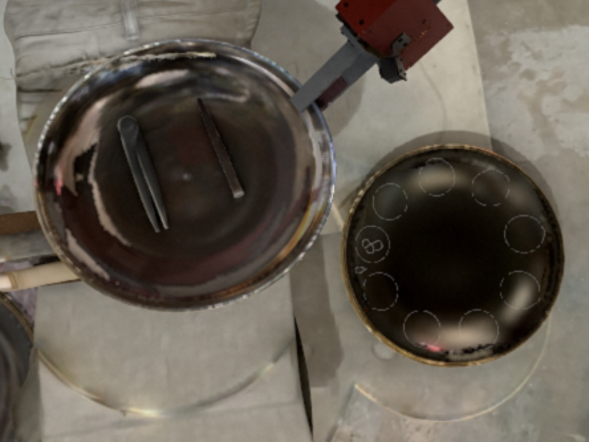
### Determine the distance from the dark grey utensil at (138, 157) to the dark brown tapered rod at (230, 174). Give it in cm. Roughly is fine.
10

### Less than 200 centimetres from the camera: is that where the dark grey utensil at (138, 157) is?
yes

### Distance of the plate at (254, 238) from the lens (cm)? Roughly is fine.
77

